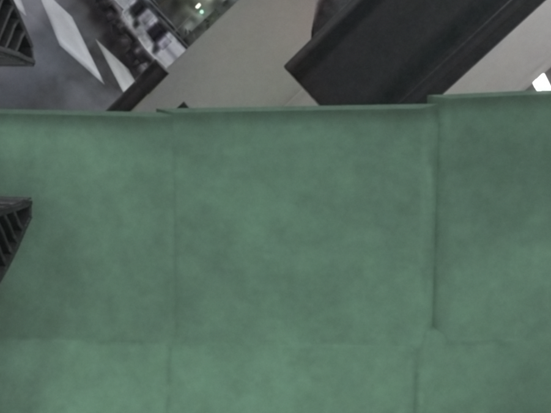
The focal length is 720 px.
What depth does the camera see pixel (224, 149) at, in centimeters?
Roughly 21.3 centimeters.
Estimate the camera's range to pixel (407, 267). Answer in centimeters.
It's roughly 21.4 centimeters from the lens.
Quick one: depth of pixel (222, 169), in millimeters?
Close to 214 millimeters.
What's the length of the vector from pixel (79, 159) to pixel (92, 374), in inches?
Somewhere around 2.7 inches.
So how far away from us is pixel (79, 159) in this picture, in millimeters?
I'd estimate 218 millimeters.
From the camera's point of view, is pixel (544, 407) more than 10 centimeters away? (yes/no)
Yes.
